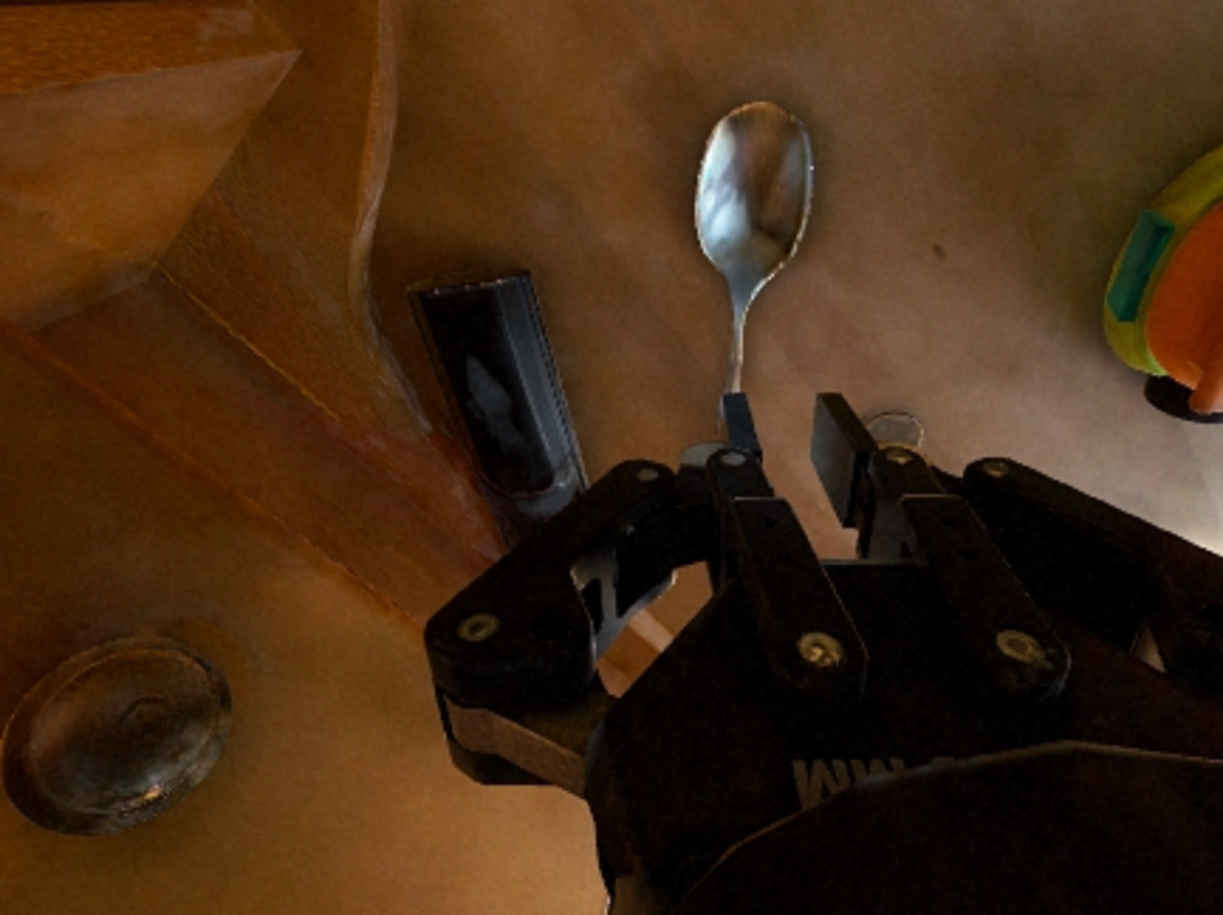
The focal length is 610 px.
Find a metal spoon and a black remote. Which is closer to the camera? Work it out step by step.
Metal spoon: at (749, 207), depth ≈ 21.3 cm
Black remote: at (538, 473), depth ≈ 27.0 cm
Compare the depths: 21.3 < 27.0
Answer: metal spoon
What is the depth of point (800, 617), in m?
0.08
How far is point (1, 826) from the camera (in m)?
0.07
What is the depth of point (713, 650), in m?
0.08
